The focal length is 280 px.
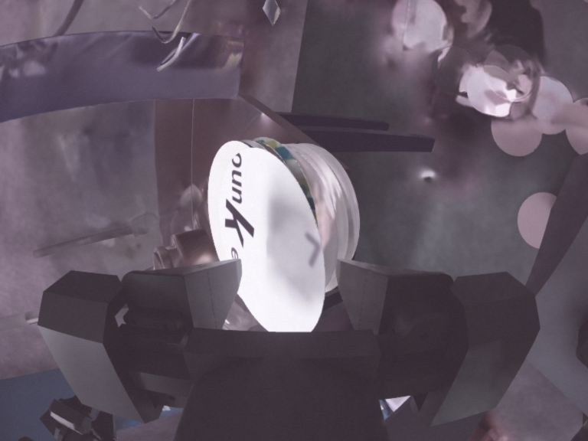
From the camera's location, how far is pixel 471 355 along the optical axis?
0.068 metres

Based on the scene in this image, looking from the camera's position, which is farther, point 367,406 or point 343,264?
point 343,264

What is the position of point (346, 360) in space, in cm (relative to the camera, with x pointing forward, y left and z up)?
(6.1, -1.2, -3.3)

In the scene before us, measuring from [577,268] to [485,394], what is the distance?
0.317 ft

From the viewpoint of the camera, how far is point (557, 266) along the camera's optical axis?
0.110m

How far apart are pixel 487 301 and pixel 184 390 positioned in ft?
0.337

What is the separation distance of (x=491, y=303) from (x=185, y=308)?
106 mm

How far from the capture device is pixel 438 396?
0.258ft

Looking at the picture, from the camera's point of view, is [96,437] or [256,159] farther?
[96,437]

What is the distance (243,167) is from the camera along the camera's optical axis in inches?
7.57

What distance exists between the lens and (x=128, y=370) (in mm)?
77

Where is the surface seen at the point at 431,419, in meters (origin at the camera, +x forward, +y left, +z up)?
(0.079, -0.051, -0.075)

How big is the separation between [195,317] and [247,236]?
0.106 metres

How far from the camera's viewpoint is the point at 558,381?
10.4 centimetres

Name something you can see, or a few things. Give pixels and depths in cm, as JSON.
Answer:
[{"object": "white lid", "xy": [288, 237], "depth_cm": 16.2}]

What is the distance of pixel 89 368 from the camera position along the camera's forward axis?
7.1 centimetres

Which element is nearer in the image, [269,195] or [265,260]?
[269,195]

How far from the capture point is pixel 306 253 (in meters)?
0.151
